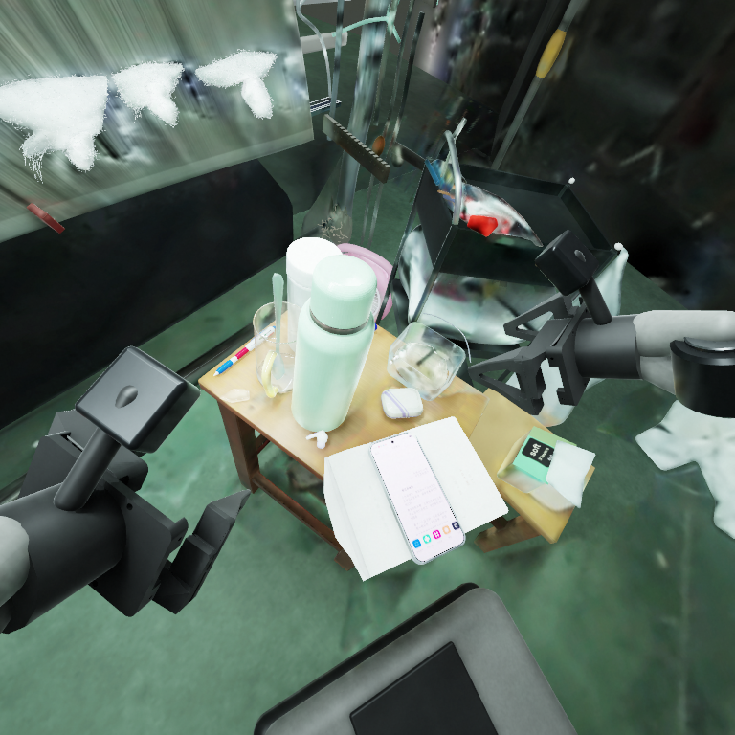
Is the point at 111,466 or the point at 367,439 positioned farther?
the point at 367,439

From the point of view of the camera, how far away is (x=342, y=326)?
13.86 inches

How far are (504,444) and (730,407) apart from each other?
56.9cm

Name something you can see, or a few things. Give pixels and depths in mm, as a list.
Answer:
- silver phone [401,473]: 485 mm
- clear plastic container [425,367]: 581 mm
- mint green thermos [337,353]: 368 mm
- tissue pack [525,462]: 691 mm
- white notebook [374,551]: 436 mm

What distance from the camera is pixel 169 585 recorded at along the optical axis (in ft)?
0.735

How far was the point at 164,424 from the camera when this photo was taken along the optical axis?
0.618ft

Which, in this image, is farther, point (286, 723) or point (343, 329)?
point (286, 723)

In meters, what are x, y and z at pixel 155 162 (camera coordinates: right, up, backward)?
(-0.274, 0.266, -0.473)

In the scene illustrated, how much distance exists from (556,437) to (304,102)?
30.29 inches

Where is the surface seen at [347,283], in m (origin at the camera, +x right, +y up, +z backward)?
(-0.018, 0.075, -0.328)

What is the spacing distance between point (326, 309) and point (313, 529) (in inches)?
23.84

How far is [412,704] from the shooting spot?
1.874 feet

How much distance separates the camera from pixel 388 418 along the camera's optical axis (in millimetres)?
549

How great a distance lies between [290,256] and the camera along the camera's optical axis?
1.473ft

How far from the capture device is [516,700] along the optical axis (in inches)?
23.82

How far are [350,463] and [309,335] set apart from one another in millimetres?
207

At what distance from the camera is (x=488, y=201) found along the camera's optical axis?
570mm

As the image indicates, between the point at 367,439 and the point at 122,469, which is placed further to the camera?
the point at 367,439
